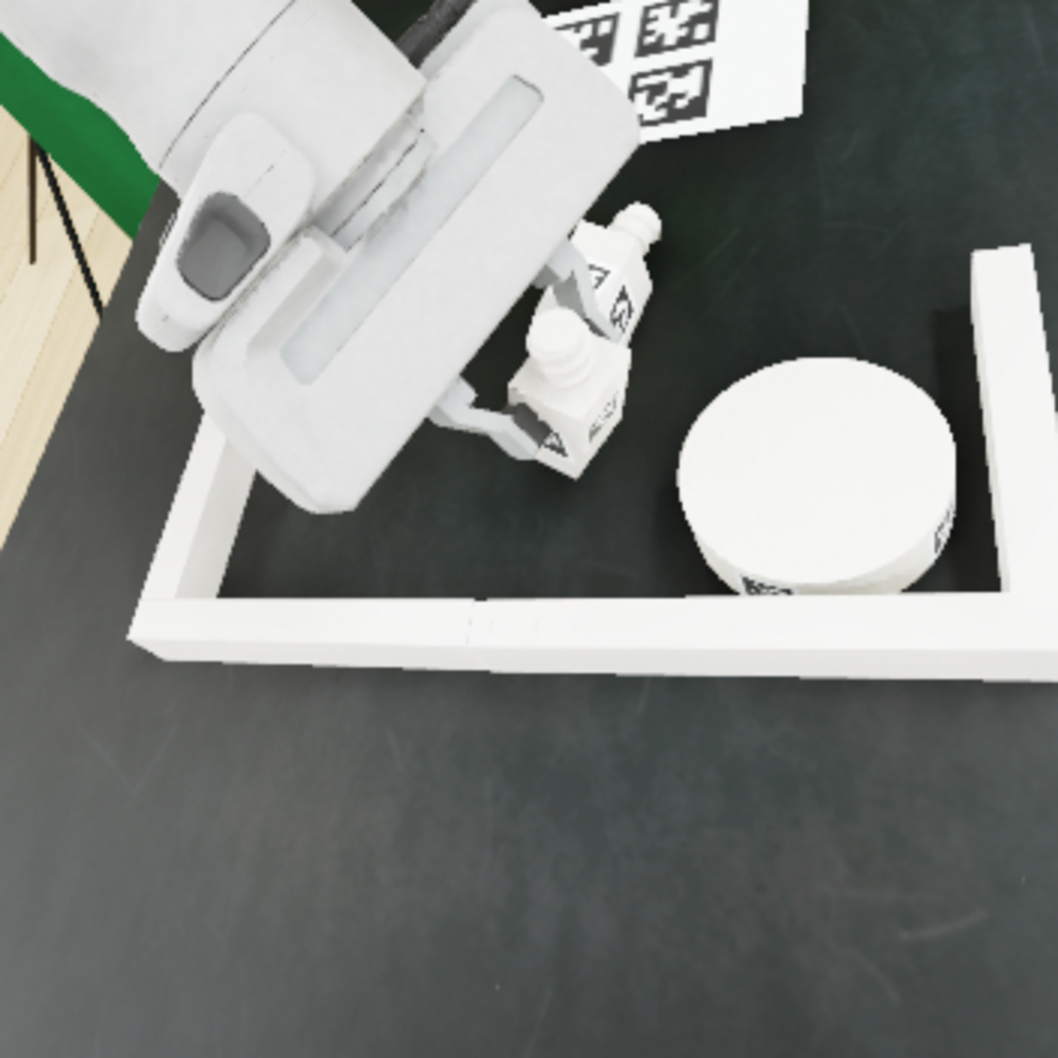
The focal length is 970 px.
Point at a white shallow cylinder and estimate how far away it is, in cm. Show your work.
Pixel: (767, 470)
Endpoints: (679, 480), (955, 474)
Apparent size = sqrt((955 - 679)**2 + (480 - 474)**2) = 276 px
Real size ~ 9.8 cm
Distance = focal length * real size / apparent size = 970 * 9.8 / 276 = 34.4 cm
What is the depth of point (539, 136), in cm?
36.1
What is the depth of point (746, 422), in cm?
38.7
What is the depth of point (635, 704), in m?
0.380
